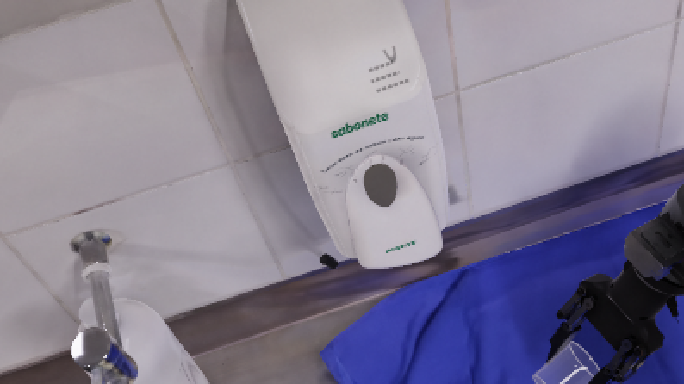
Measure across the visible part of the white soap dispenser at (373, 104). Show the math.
Physical span: about 10.2 cm
Opposite edges: (288, 134), (428, 85)
Apparent span = sqrt((428 - 288)^2 + (134 - 85)^2) = 148 px
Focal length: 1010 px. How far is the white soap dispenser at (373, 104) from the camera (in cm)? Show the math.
Distance = focal length * physical span / apparent span = 1010 * 10.2 / 148 = 69.6 cm
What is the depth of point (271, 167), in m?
0.89
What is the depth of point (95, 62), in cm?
73.4
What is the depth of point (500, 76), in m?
0.88
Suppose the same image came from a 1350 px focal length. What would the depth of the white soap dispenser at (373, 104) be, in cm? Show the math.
Distance = focal length * physical span / apparent span = 1350 * 10.2 / 148 = 93.0 cm
